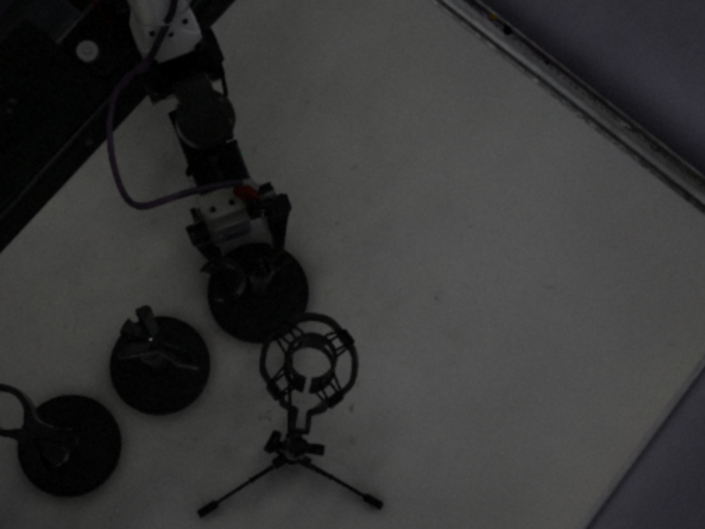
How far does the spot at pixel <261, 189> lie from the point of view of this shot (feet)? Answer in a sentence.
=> The z-distance from the camera to the spot at pixel <261, 189> is 3.8 feet.
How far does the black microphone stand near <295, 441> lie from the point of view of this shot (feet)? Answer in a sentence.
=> The z-distance from the camera to the black microphone stand near <295, 441> is 3.5 feet.
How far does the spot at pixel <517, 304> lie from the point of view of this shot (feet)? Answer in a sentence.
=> The z-distance from the camera to the spot at pixel <517, 304> is 4.3 feet.
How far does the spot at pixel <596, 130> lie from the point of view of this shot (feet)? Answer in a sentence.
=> The z-distance from the camera to the spot at pixel <596, 130> is 4.5 feet.
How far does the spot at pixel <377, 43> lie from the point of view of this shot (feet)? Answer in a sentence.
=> The z-distance from the camera to the spot at pixel <377, 43> is 4.5 feet.
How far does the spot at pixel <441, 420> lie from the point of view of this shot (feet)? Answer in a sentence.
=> The z-distance from the camera to the spot at pixel <441, 420> is 4.2 feet.
